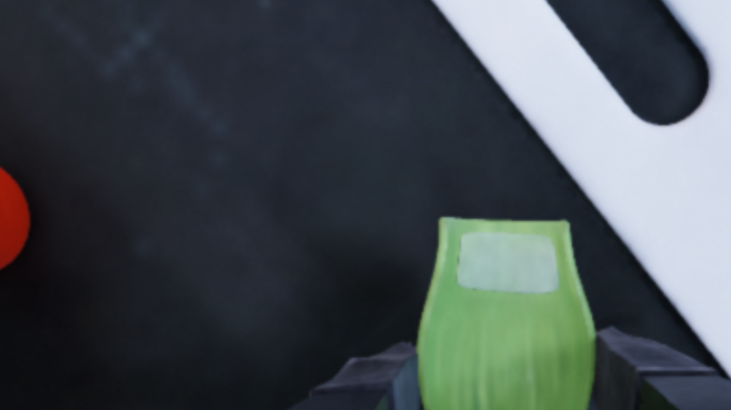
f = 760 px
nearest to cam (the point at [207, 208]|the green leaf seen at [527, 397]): the green leaf seen at [527, 397]
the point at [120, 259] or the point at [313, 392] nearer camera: the point at [313, 392]
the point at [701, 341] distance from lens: 18.2 centimeters
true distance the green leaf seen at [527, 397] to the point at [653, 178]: 6.7 centimeters
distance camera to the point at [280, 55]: 19.6 centimeters
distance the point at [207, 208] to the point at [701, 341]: 13.1 centimeters
